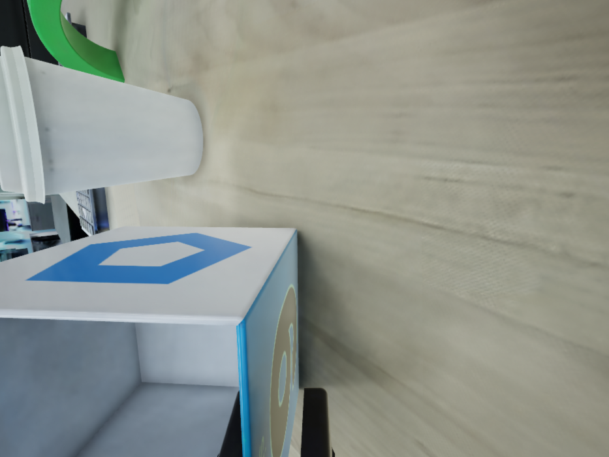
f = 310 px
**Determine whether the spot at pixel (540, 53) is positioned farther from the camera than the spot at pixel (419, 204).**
no

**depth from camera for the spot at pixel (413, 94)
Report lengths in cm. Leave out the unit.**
10.0

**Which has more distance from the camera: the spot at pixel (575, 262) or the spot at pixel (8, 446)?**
spot at pixel (8, 446)

